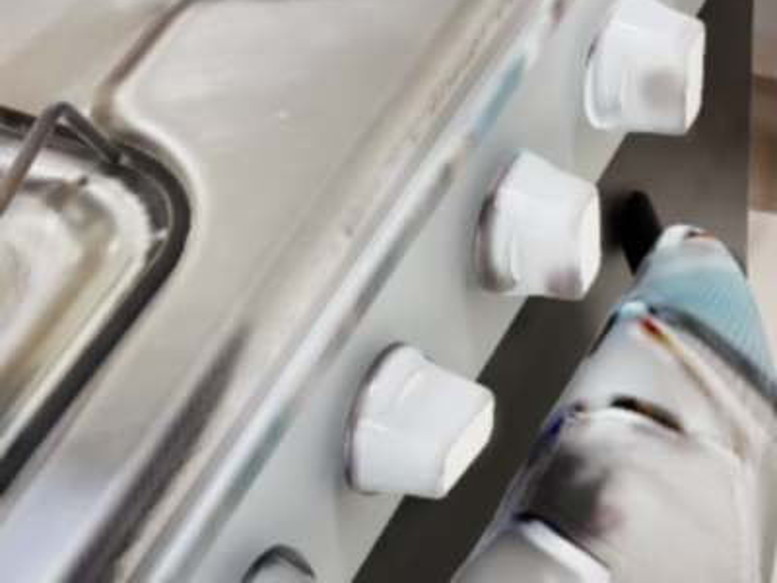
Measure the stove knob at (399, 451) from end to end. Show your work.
True size: about 3.4 cm
Opposite edges: (373, 497), (448, 369)
Apparent size = sqrt((448 - 373)^2 + (497 - 369)^2) = 148 px
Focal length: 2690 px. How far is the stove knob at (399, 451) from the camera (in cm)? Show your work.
Depth = focal length * true size / apparent size = 2690 * 3.4 / 148 = 61.8 cm
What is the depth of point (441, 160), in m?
0.617
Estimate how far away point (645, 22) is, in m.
0.676
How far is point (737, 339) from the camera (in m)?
0.766
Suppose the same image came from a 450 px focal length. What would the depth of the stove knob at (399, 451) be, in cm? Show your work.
Depth = focal length * true size / apparent size = 450 * 3.4 / 148 = 10.3 cm
